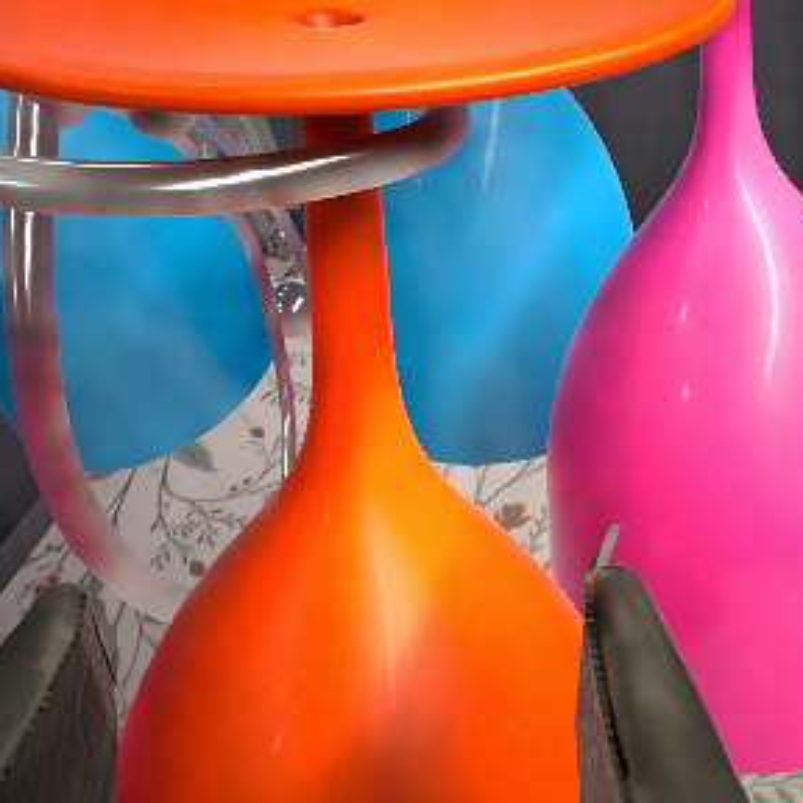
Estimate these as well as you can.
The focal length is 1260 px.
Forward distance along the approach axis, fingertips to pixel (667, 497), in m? 0.083 meters
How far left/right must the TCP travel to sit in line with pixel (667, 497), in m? 0.044 meters right
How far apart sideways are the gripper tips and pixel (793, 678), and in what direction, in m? 0.069 meters right
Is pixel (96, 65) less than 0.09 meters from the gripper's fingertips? yes
